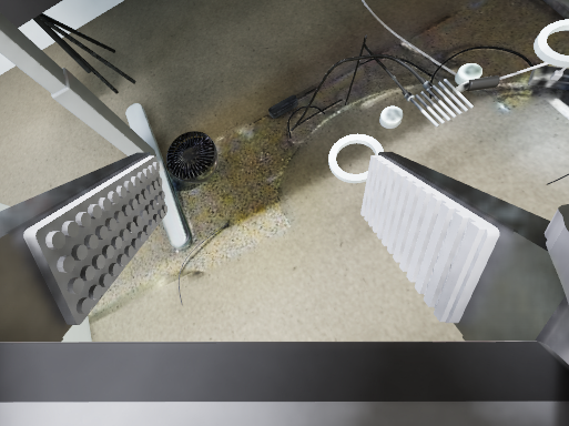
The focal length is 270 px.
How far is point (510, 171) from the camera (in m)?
0.713
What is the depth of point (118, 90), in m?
1.181
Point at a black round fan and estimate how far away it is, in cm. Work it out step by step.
Location: (182, 165)
Edges: (166, 156), (218, 156)
Span in the image = 218 − 166 = 52 px
Actual span ≈ 17.9 cm
Depth = focal length × actual span ÷ span in the image = 270 × 17.9 ÷ 52 = 92.9 cm
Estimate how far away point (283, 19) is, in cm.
108.0
